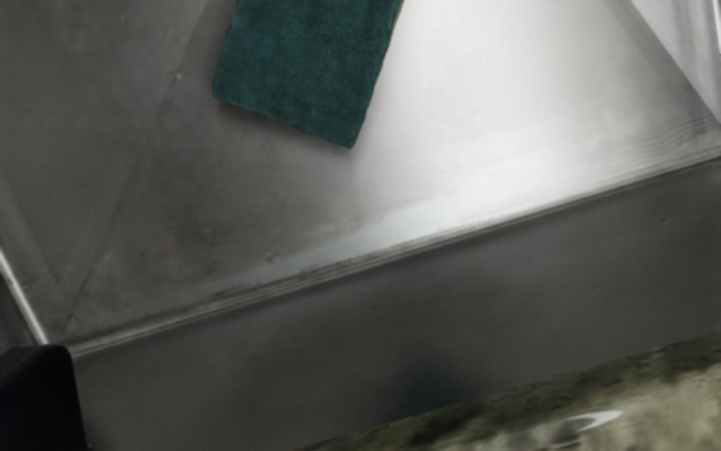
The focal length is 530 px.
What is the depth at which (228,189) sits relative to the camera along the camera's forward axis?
0.272 metres

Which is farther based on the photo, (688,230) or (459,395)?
(688,230)

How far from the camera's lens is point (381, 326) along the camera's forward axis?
0.208 meters

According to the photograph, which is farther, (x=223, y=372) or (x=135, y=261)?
(x=135, y=261)

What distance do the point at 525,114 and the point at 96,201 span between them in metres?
0.223

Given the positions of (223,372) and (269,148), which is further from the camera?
(269,148)

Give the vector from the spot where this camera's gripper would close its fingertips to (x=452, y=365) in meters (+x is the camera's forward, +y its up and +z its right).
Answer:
(0.086, -0.024, 0.024)

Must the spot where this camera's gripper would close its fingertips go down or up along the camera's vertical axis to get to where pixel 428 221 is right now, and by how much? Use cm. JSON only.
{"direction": "up", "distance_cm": 2.3}

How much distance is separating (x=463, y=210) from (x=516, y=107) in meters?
0.057

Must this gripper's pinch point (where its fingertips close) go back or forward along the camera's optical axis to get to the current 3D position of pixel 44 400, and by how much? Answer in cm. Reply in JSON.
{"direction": "back", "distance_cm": 2.0}

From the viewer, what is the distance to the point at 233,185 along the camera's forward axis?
27.1 centimetres

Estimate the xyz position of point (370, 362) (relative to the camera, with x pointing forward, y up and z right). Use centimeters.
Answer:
(18.6, -4.8, 0.3)

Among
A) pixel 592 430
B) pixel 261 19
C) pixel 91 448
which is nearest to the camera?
pixel 592 430

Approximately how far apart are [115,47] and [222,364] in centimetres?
16.1

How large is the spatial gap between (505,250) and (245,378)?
12.4cm

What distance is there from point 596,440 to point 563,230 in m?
0.126

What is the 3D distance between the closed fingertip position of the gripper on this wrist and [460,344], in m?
0.102

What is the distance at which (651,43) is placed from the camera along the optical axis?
9.87 inches

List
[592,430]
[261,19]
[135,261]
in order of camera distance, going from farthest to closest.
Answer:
1. [135,261]
2. [261,19]
3. [592,430]

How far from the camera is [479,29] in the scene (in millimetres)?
252

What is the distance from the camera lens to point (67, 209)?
0.901 feet

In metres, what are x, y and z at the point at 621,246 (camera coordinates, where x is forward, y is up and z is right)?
(0.207, -0.008, 0.102)

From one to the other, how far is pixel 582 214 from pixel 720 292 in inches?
3.60

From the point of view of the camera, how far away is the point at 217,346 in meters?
0.239

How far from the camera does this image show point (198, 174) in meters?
0.270

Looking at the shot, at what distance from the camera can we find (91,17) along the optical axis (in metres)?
0.252

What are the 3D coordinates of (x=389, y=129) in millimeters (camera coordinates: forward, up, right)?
(263, 48, 14)
